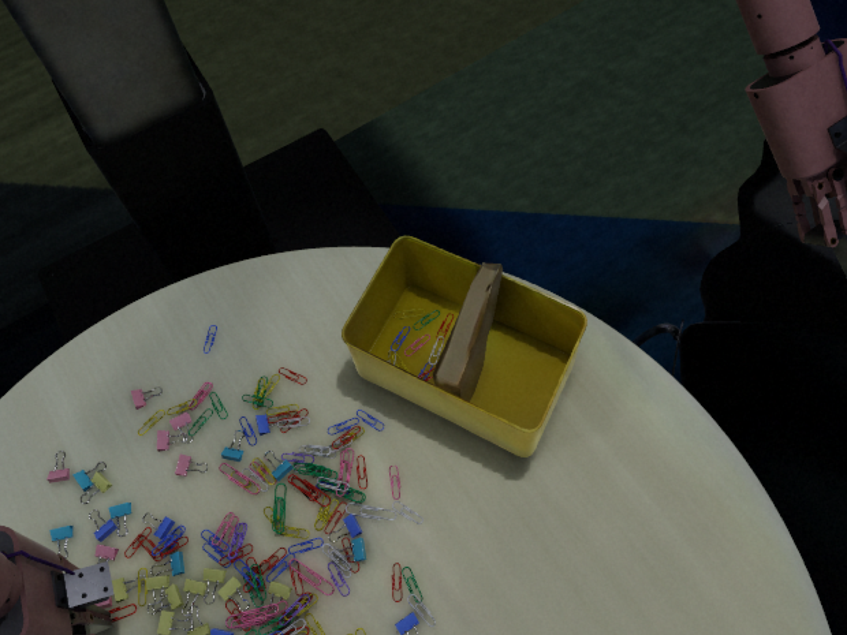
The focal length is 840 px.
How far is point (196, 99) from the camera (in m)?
0.88
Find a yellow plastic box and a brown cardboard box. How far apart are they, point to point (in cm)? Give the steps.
Yellow plastic box: pixel (549, 324), depth ≈ 84.4 cm
Brown cardboard box: pixel (454, 370), depth ≈ 75.4 cm
Offset in the image plane ≈ 10.5 cm
Depth offset = 84.4 - 75.4 = 9.0 cm
Straight-line distance = √(offset in the image plane² + depth offset²) = √(10.5² + 9.0²) = 13.8 cm
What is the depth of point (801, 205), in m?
0.70
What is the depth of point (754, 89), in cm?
66.0
